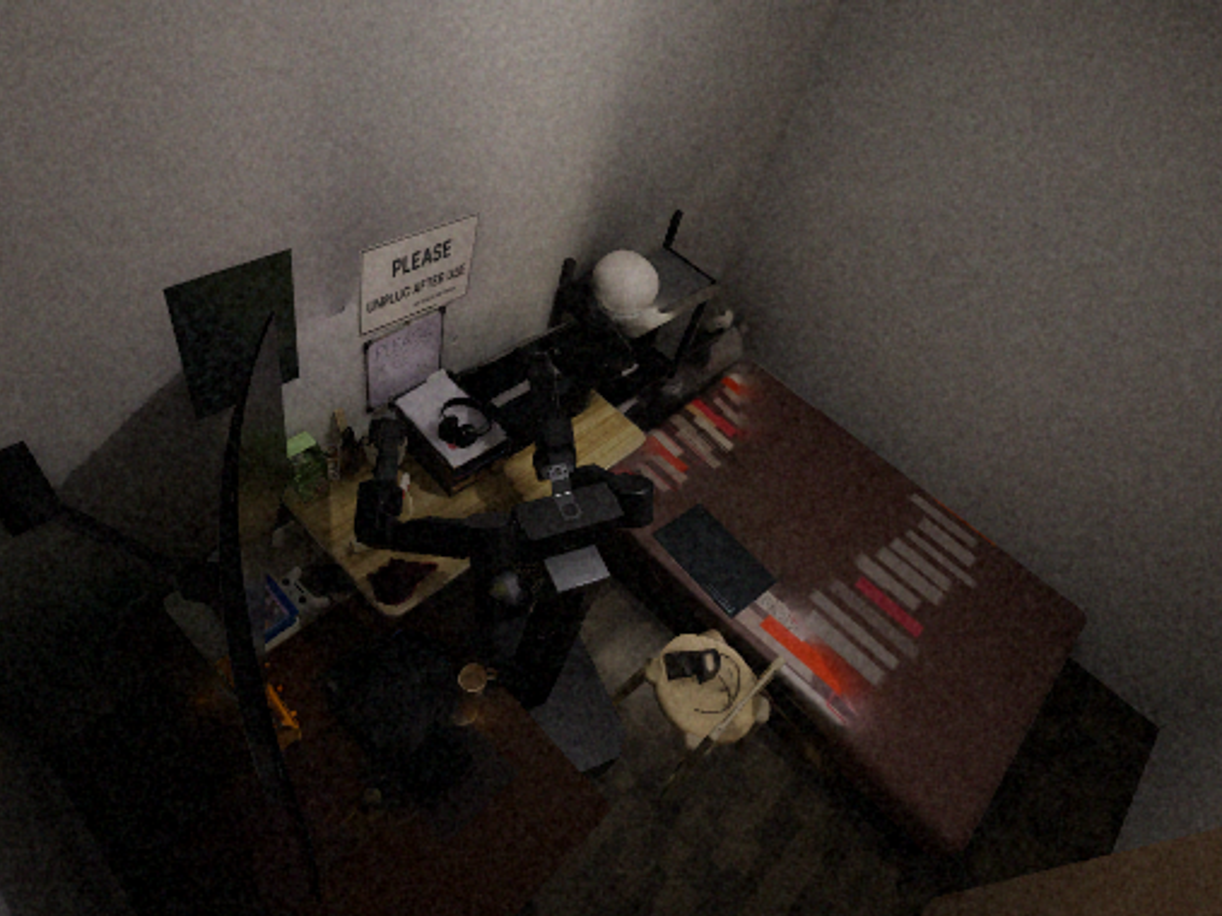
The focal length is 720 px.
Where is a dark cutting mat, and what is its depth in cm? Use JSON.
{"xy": [731, 565], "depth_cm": 287.2}
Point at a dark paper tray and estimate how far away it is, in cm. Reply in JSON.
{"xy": [442, 476], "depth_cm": 234.0}
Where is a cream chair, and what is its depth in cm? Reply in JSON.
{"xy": [753, 705], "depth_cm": 248.7}
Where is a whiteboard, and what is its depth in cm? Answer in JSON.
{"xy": [384, 367], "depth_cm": 228.0}
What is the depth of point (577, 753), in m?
2.462
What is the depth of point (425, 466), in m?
2.408
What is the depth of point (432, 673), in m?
2.058
